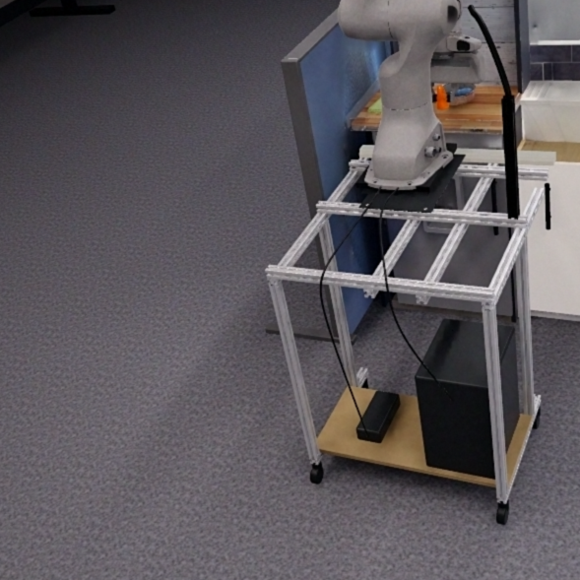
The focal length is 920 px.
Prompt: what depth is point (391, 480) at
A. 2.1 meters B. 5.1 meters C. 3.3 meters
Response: A

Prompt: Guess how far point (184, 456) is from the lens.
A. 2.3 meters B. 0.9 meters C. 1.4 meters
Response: A

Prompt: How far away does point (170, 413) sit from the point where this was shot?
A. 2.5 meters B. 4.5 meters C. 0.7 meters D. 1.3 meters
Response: A

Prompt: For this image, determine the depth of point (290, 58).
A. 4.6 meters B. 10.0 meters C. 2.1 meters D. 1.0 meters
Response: C

